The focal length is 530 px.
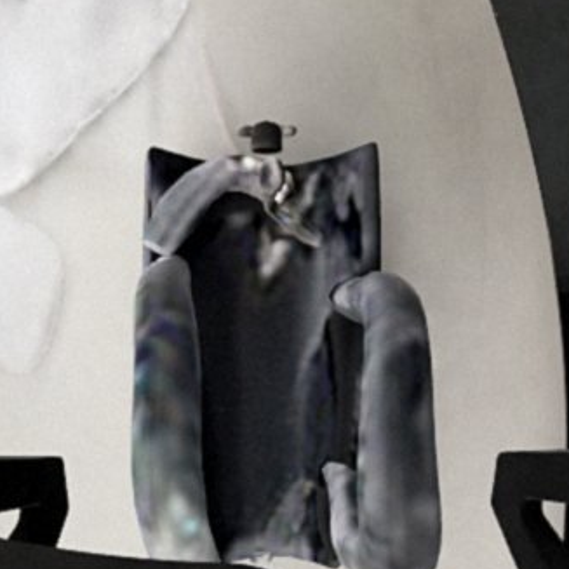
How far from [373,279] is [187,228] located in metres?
0.068

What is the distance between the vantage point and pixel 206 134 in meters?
0.316

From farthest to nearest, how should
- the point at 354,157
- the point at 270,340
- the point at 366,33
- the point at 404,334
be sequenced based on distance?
the point at 366,33, the point at 270,340, the point at 354,157, the point at 404,334

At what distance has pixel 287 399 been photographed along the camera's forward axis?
20.9 centimetres

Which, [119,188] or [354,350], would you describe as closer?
[354,350]

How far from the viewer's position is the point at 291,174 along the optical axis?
19.4 cm

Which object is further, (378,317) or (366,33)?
(366,33)

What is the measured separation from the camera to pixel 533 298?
0.341m

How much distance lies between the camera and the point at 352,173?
7.14 inches

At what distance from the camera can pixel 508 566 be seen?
0.372m

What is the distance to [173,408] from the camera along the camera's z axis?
10.7 centimetres

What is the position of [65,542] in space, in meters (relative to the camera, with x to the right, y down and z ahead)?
(-0.164, 0.202, 0.349)

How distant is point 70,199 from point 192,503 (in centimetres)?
26.4

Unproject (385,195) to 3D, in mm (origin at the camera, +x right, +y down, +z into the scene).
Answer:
(64, -55, 327)

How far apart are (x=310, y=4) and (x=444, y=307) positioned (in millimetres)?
217

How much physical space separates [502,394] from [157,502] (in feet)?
1.016

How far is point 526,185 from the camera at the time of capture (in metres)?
0.331
